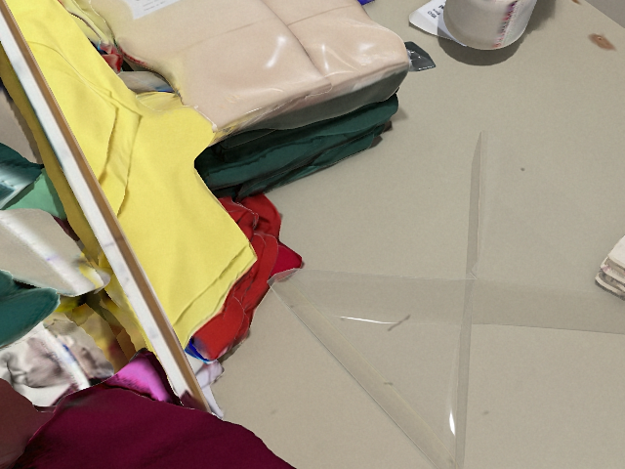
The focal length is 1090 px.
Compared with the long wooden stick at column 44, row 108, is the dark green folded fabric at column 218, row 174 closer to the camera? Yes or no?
No.

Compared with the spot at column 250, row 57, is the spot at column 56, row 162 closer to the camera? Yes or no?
Yes.

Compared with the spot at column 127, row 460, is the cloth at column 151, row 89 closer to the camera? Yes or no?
No.

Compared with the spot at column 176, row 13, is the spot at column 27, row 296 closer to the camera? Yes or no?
Yes.

